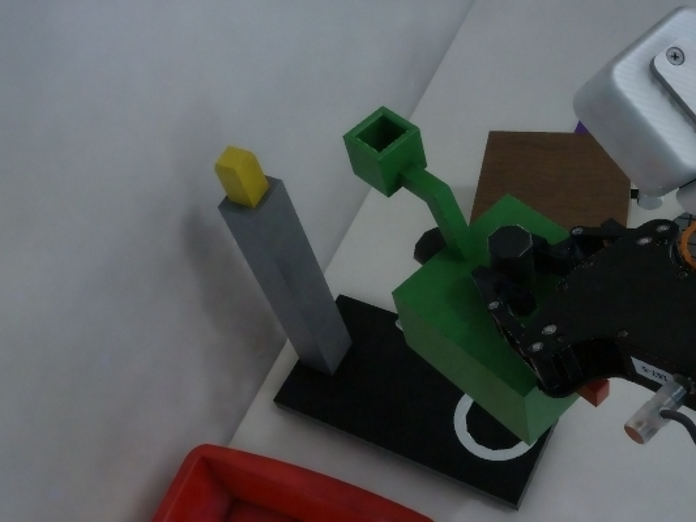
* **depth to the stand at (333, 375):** 66 centimetres
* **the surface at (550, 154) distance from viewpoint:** 67 centimetres
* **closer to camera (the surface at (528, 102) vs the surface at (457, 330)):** the surface at (457, 330)
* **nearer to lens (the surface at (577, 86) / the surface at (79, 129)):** the surface at (79, 129)
